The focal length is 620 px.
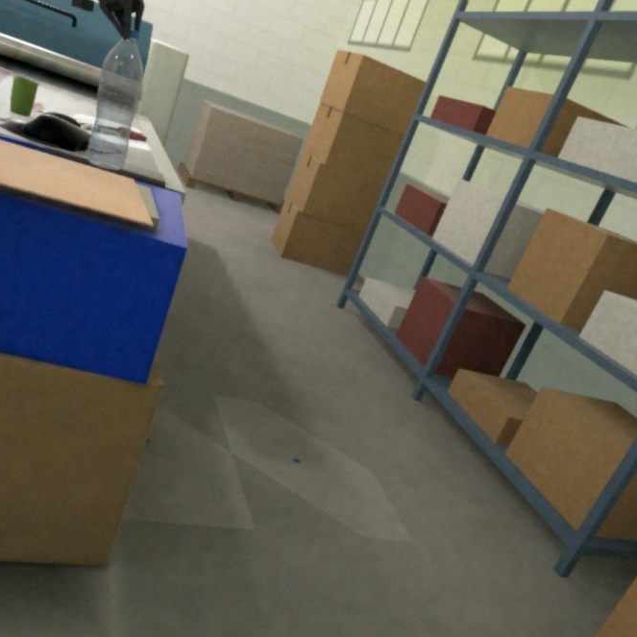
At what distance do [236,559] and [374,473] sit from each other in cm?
84.5

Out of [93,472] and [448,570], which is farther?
[448,570]

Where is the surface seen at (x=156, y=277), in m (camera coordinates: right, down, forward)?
(-0.332, -0.084, 1.267)

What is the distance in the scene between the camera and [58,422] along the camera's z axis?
134.2 cm

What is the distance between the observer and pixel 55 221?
118.3 cm

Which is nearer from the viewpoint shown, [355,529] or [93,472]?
[93,472]

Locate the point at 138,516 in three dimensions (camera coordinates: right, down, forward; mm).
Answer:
(-513, 565, 1755)

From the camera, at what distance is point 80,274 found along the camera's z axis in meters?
1.233

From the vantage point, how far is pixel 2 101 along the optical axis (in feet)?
6.512

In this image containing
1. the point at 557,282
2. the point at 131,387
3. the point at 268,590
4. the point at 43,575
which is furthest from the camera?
the point at 557,282

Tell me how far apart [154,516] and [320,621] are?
550mm

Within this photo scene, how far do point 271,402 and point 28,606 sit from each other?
1.421m

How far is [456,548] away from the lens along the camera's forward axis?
219.1 cm

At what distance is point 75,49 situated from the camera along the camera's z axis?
2817mm

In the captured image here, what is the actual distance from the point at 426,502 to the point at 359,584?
2.095 feet

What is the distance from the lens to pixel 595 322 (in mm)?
2438

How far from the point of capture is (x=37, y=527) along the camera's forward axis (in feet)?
4.723
